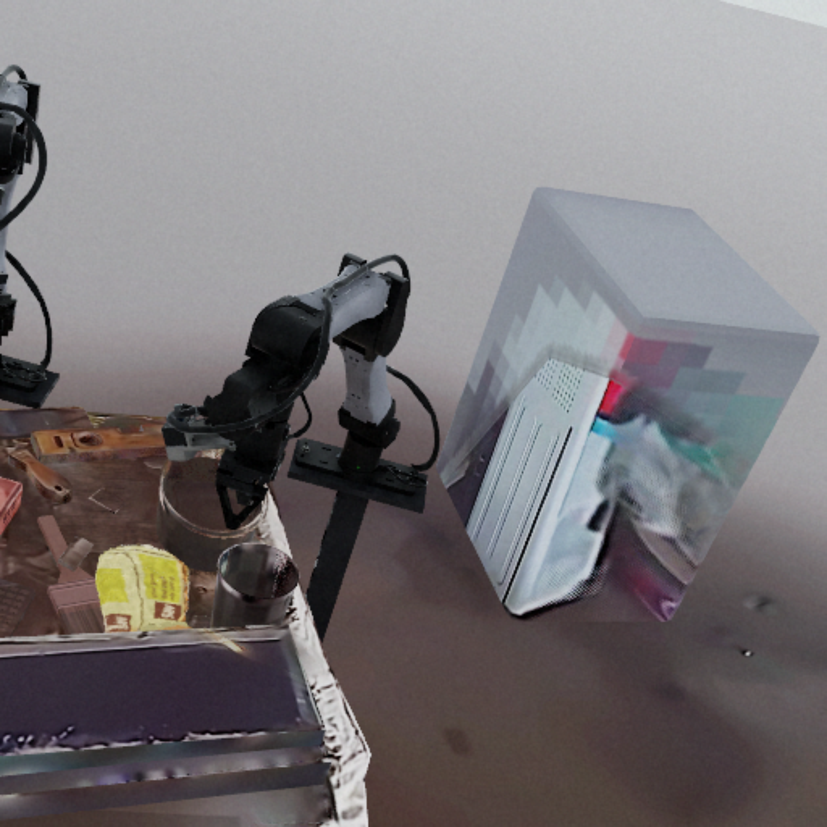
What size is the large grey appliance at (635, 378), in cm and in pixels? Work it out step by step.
Physical size ≈ 105.2 cm
Edge pixels: (550, 621), (695, 211)
Size in the image = √((695 − 550)² + (621 − 211)²) = 435 px
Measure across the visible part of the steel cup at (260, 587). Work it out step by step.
Physical size ≈ 9.6 cm
Edge pixels: (216, 582), (293, 592)
Size in the image = √((293 − 216)² + (592 − 582)²) = 78 px
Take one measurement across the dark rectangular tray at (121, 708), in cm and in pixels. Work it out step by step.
Physical size ≈ 19.9 cm
Edge pixels: (148, 631), (166, 800)
Size in the image = √((166 − 148)² + (800 − 631)²) = 170 px
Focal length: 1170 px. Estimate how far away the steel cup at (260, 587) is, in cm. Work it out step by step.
Distance = focal length × physical size / size in the image = 1170 × 9.6 / 78 = 144.0 cm
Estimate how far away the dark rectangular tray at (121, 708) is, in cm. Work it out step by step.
Distance = focal length × physical size / size in the image = 1170 × 19.9 / 170 = 137.0 cm
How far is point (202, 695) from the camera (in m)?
1.334
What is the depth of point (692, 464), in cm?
261.5
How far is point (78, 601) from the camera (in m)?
1.487
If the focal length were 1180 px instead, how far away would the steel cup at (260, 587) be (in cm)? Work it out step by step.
Distance = focal length × physical size / size in the image = 1180 × 9.6 / 78 = 145.2 cm
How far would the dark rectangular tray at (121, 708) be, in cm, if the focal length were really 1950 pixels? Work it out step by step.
Distance = focal length × physical size / size in the image = 1950 × 19.9 / 170 = 228.3 cm
